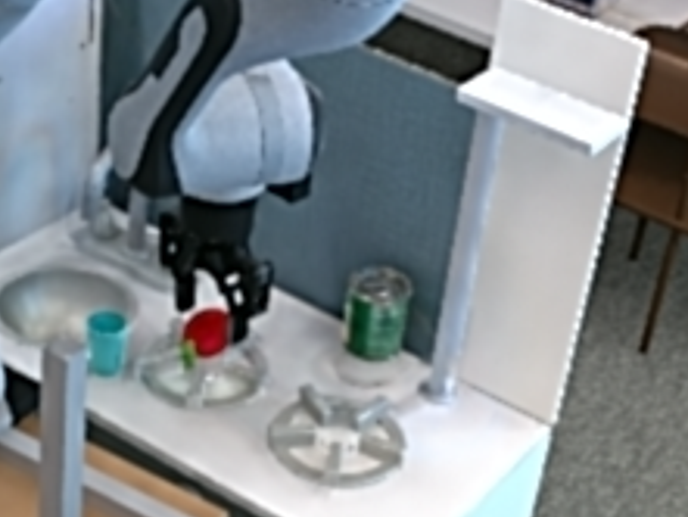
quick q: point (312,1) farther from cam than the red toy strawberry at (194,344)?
nope

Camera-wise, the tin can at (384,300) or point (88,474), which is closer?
point (88,474)

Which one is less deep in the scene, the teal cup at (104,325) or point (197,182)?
point (197,182)

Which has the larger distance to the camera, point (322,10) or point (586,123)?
point (586,123)

